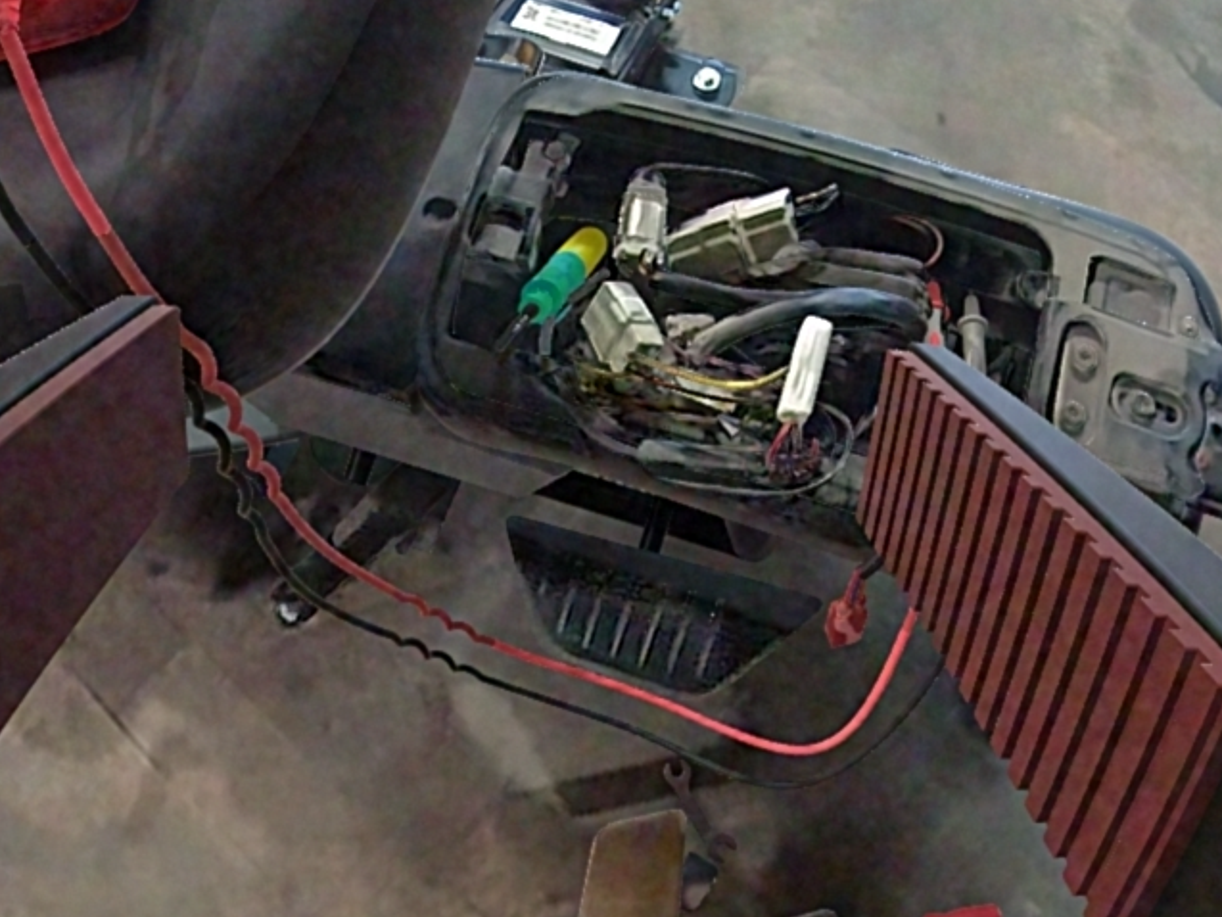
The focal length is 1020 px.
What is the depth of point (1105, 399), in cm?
33.8
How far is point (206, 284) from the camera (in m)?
0.208
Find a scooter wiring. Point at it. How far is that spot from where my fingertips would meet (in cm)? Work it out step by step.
Where the fingertips would meet: at (529, 378), depth ≈ 12.5 cm
Scooter wiring: at (695, 438), depth ≈ 37.6 cm
Ahead = object depth - fingertip depth = 37.6 - 12.5 = 25.1 cm
Right of the fingertips ≈ 6.1 cm
Down from the fingertips ≈ -1.9 cm
Straight-line distance = sqrt(ahead^2 + right^2 + down^2) = sqrt(25.1^2 + 6.1^2 + (-1.9)^2) = 25.9 cm
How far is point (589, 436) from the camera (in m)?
0.381
